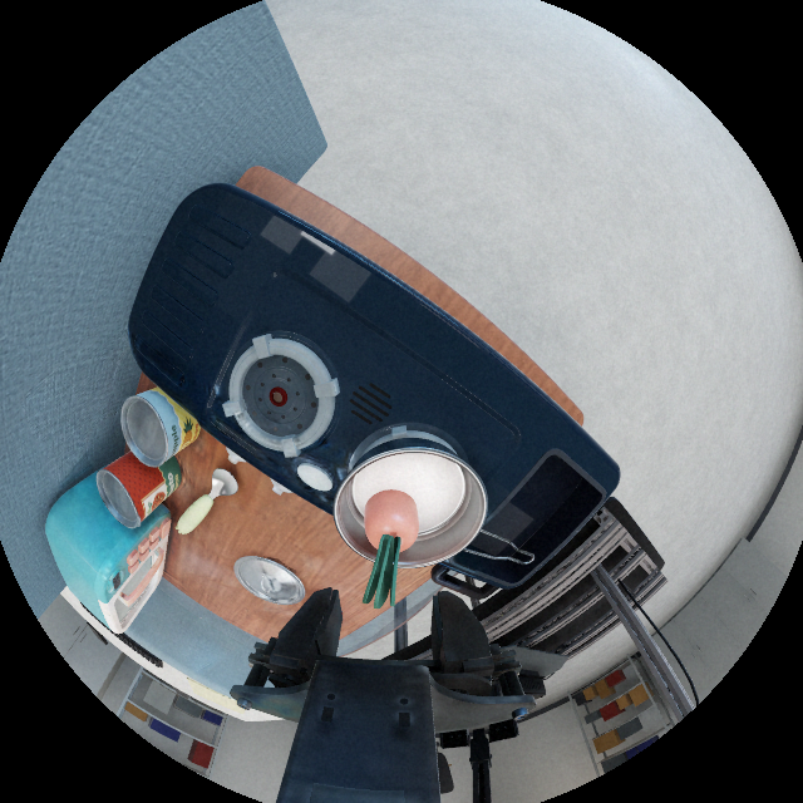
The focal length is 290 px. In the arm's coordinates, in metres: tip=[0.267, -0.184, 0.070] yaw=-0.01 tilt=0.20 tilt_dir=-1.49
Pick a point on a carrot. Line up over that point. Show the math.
Carrot: pixel (383, 521)
Going straight down, the gripper lands at: (385, 583)
Offset right in the picture ~ -0.003 m
Offset up in the picture ~ 0.009 m
Picture right, in the arm's axes = (cos(yaw), sin(yaw)) = (cos(-0.01), sin(-0.01)) = (1.000, -0.010)
Picture up, in the arm's axes = (-sin(yaw), cos(yaw)) = (0.010, 1.000)
Move = offset right * picture right + offset up * picture up = -0.003 * (1.000, -0.010) + 0.009 * (0.010, 1.000) = (-0.003, 0.009) m
New position = tip + move = (0.267, -0.184) + (-0.003, 0.009) = (0.264, -0.175) m
Length of the move = sqrt((-0.003)**2 + 0.009**2) = 0.009 m
Lined up to begin with (within 0.02 m)? 0.009 < 0.02, so yes
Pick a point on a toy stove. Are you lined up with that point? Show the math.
Toy stove: pixel (285, 377)
Going straight down, the gripper lands at: (385, 583)
Offset right in the picture ~ -0.069 m
Offset up in the picture ~ 0.091 m
Picture right, in the arm's axes = (cos(yaw), sin(yaw)) = (cos(-0.01), sin(-0.01)) = (1.000, -0.010)
Picture up, in the arm's axes = (-sin(yaw), cos(yaw)) = (0.010, 1.000)
Move = offset right * picture right + offset up * picture up = -0.069 * (1.000, -0.010) + 0.091 * (0.010, 1.000) = (-0.068, 0.092) m
New position = tip + move = (0.267, -0.184) + (-0.068, 0.092) = (0.199, -0.092) m
Length of the move = sqrt((-0.068)**2 + 0.092**2) = 0.114 m
Lined up (within 0.02 m)? 0.114 >= 0.02, so no
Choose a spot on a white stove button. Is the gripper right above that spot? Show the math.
White stove button: pixel (313, 476)
Going straight down, the gripper lands at: (385, 583)
Offset right in the picture ~ -0.056 m
Offset up in the picture ~ 0.016 m
Picture right, in the arm's axes = (cos(yaw), sin(yaw)) = (cos(-0.01), sin(-0.01)) = (1.000, -0.010)
Picture up, in the arm's axes = (-sin(yaw), cos(yaw)) = (0.010, 1.000)
Move = offset right * picture right + offset up * picture up = -0.056 * (1.000, -0.010) + 0.016 * (0.010, 1.000) = (-0.056, 0.017) m
New position = tip + move = (0.267, -0.184) + (-0.056, 0.017) = (0.211, -0.167) m
Length of the move = sqrt((-0.056)**2 + 0.017**2) = 0.059 m
Lined up (within 0.02 m)? 0.059 >= 0.02, so no
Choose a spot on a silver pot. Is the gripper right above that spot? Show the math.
Silver pot: pixel (464, 498)
Going straight down, the gripper lands at: (385, 583)
Offset right in the picture ~ 0.055 m
Offset up in the picture ~ 0.003 m
Picture right, in the arm's axes = (cos(yaw), sin(yaw)) = (cos(-0.01), sin(-0.01)) = (1.000, -0.010)
Picture up, in the arm's axes = (-sin(yaw), cos(yaw)) = (0.010, 1.000)
Move = offset right * picture right + offset up * picture up = 0.055 * (1.000, -0.010) + 0.003 * (0.010, 1.000) = (0.055, 0.002) m
New position = tip + move = (0.267, -0.184) + (0.055, 0.002) = (0.322, -0.182) m
Length of the move = sqrt(0.055**2 + 0.002**2) = 0.055 m
Lined up (within 0.02 m)? 0.055 >= 0.02, so no
